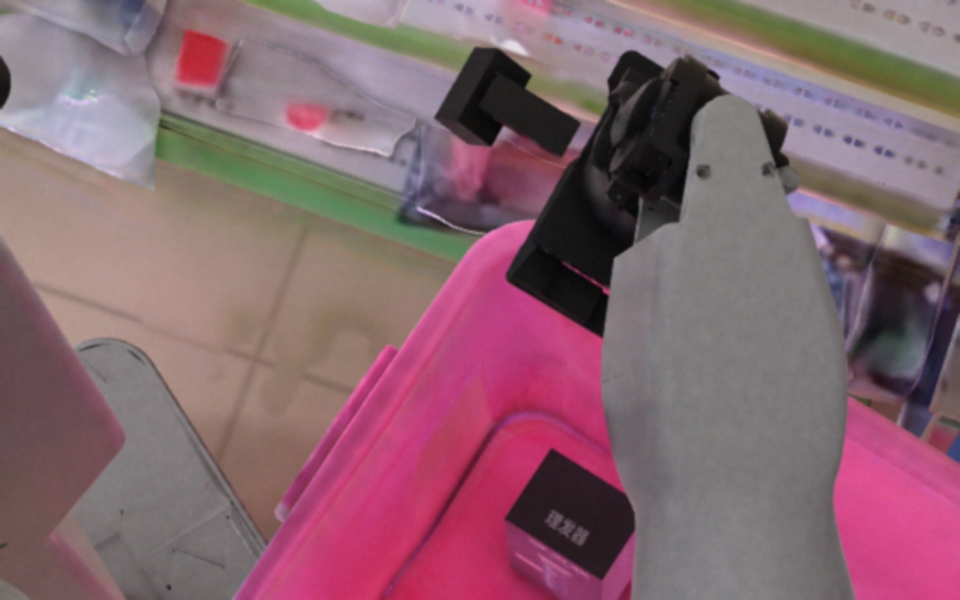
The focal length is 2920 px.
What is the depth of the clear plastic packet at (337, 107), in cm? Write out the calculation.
Physical span ≈ 17.0 cm
Endpoints: (226, 71), (407, 131)
Span in the image = √((407 - 226)² + (131 - 71)²) = 191 px
Distance = focal length × physical span / span in the image = 2920 × 17.0 / 191 = 259.9 cm
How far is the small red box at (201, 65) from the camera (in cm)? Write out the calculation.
Physical span ≈ 5.3 cm
Endpoints: (191, 92), (213, 37)
Span in the image = √((213 - 191)² + (92 - 37)²) = 59 px
Distance = focal length × physical span / span in the image = 2920 × 5.3 / 59 = 262.3 cm
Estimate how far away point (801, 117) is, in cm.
226.9
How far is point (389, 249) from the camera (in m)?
2.743
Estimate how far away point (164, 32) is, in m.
2.627
